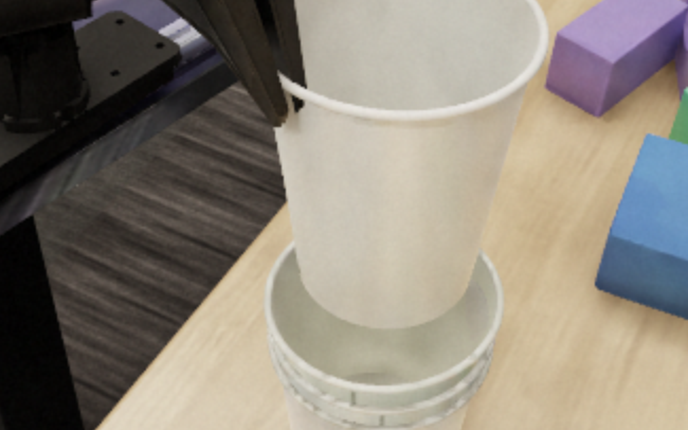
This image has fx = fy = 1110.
Q: The purple rectangular block at (623, 20) is how far from the camera?
(A) 0.604 m
(B) 0.275 m
A: (A)
Q: Pixel (411, 45) is how far from the camera?
(A) 0.337 m
(B) 2.139 m
(C) 0.624 m
(D) 1.156 m
A: (A)
Q: The white cup at (346, 407) is how far from the camera?
(A) 0.194 m
(B) 0.352 m
(C) 0.059 m
(D) 0.107 m
A: (B)
